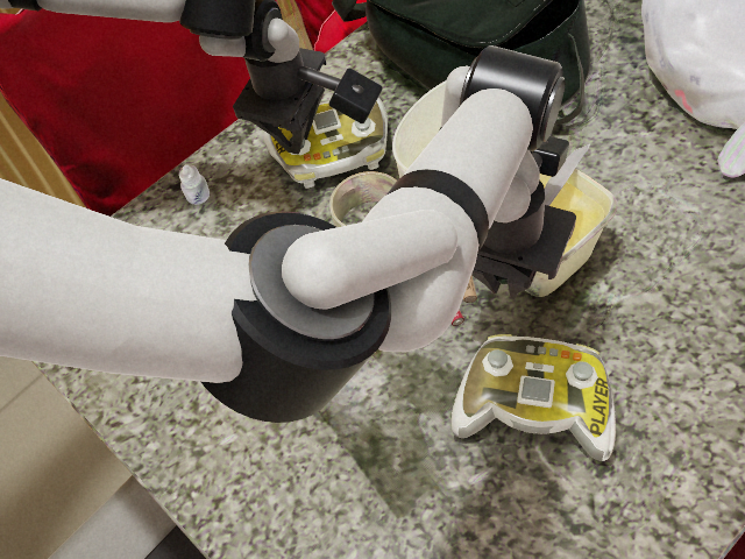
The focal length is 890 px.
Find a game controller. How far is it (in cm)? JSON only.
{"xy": [524, 376], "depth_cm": 82.1}
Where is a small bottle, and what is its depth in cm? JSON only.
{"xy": [193, 193], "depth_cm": 102.3}
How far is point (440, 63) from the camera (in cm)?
102.2
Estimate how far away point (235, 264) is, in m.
0.40
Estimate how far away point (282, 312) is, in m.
0.39
